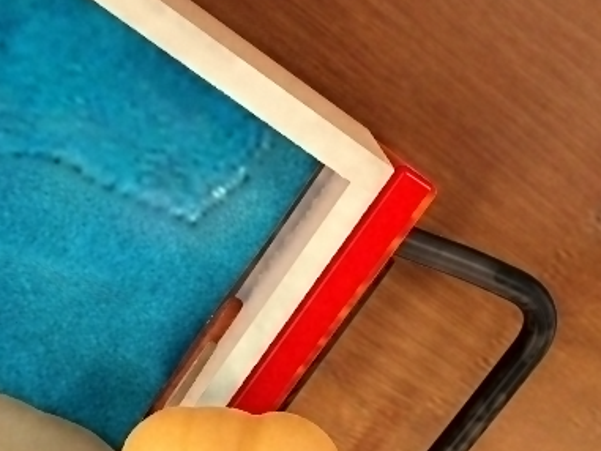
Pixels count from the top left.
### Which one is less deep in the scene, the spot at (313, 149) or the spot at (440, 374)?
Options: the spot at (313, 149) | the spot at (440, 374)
the spot at (313, 149)

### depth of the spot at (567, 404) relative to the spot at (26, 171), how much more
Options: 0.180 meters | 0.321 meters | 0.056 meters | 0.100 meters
0.056 meters

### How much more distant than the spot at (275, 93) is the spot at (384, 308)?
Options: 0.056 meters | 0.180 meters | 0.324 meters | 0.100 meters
0.100 meters

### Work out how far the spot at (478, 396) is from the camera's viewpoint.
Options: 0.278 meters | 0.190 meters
0.190 meters

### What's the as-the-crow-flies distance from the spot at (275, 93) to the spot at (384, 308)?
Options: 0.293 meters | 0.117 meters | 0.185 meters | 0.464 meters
0.117 meters

